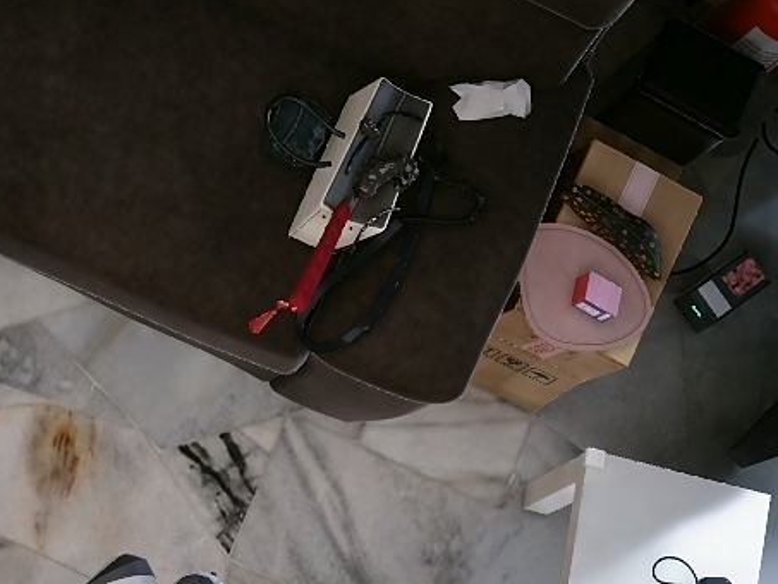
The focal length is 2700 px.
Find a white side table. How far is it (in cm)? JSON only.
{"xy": [713, 519], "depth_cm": 473.4}
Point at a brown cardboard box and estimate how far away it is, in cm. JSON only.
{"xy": [519, 377], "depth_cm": 495.7}
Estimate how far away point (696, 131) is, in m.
4.911
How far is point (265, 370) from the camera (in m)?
4.834
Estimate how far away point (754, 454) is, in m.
5.050
